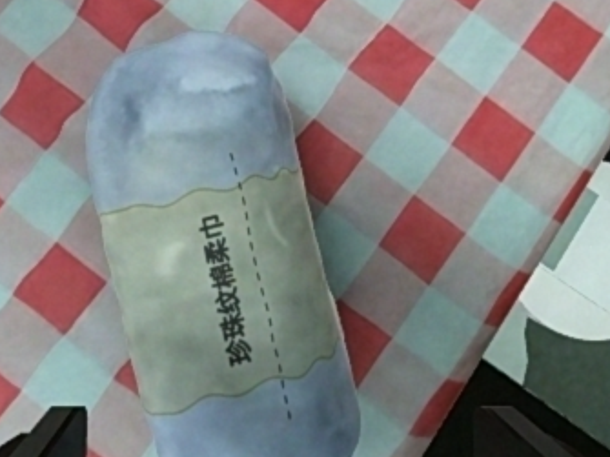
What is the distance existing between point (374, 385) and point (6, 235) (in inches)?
9.77

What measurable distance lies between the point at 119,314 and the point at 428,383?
0.649 feet

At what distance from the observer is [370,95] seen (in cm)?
29.1

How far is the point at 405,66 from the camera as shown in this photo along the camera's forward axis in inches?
11.53

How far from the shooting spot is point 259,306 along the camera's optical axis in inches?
7.21

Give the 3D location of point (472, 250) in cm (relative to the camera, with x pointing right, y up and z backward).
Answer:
(10.2, -0.7, -31.4)

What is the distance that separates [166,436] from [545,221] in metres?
0.263

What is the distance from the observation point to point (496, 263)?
31.7 cm

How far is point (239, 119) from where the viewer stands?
17.6cm

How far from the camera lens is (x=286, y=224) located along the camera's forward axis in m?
0.188

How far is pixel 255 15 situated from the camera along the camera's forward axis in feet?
0.892

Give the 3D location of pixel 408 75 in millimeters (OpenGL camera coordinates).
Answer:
(66, 104, -294)

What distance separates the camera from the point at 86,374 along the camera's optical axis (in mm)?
282

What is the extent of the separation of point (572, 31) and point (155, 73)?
0.286 meters

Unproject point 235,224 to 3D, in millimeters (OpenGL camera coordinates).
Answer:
(-29, 4, -177)

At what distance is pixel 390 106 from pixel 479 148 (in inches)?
2.53

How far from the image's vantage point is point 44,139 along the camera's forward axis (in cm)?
26.0
